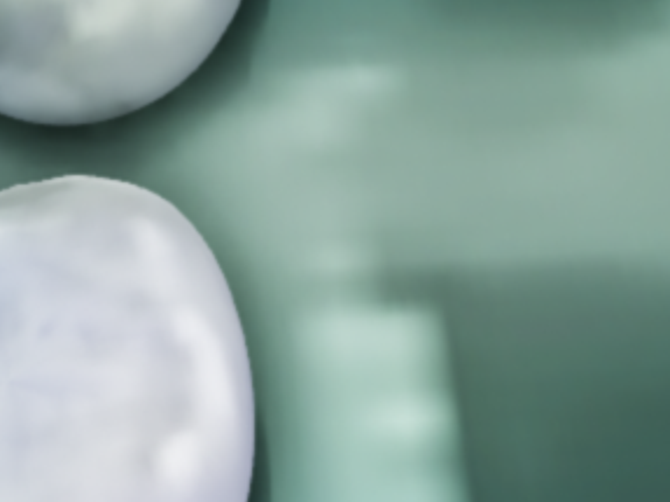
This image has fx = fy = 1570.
Point (554, 286) has a depth from the camera of 230 mm.
The distance separating point (458, 236) and point (570, 311) is roughly 20 mm.
distance from point (243, 73) to point (253, 251) is roughly 31 mm
Looking through the camera, point (253, 251) is about 230 mm away.
Point (570, 311) is at a depth of 228 mm.
The direct distance between point (554, 286) and point (311, 19) works out to 59 mm.
Seen from the camera, point (243, 73) lies at a depth of 244 mm.
